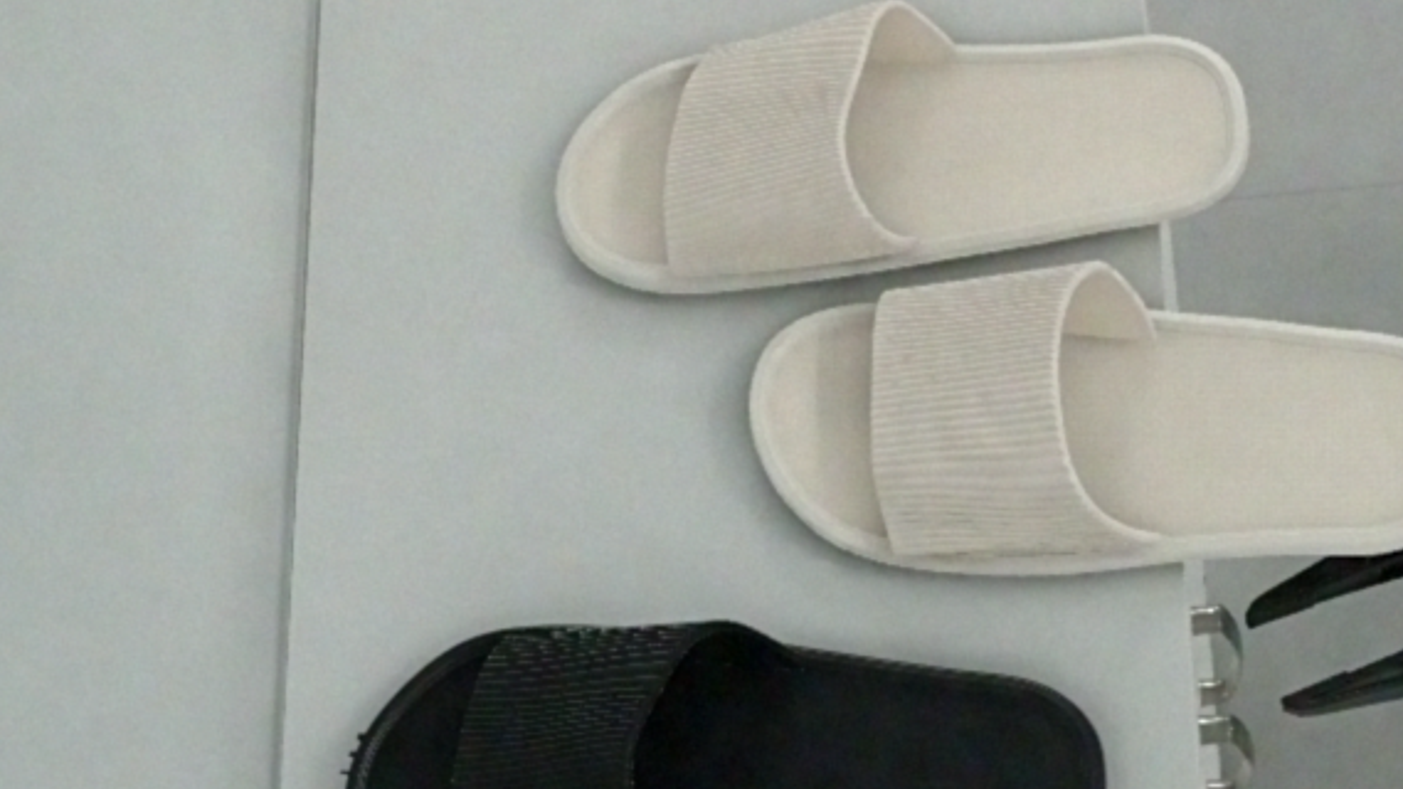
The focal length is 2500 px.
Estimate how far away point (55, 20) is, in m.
0.743
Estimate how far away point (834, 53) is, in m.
0.886
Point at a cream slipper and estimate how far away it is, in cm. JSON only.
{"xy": [1216, 408], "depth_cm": 87.5}
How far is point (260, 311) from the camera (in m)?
0.885
